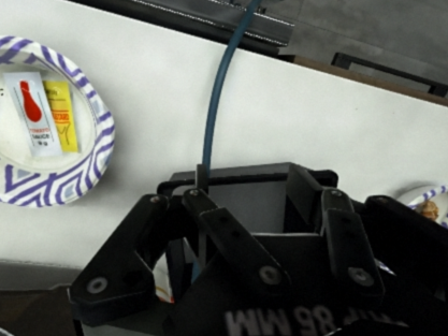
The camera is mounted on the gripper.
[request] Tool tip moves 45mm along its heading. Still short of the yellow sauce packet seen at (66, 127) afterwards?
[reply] Yes.
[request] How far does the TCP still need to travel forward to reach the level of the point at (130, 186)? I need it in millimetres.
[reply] 91
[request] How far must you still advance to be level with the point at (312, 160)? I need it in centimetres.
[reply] 11.4
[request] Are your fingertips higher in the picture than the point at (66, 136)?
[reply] No.
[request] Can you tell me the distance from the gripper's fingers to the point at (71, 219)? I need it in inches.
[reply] 8.8
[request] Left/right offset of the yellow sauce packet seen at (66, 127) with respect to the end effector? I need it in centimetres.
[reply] left 16.2
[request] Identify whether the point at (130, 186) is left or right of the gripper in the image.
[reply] left
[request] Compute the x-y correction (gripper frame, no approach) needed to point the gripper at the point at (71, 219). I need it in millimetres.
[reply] left 181, then down 98
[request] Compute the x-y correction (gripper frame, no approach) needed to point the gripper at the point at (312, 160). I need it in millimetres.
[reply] right 103, then down 36
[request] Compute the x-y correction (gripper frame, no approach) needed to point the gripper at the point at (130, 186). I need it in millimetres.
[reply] left 110, then down 58
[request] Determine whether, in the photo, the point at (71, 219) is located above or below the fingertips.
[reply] Below.
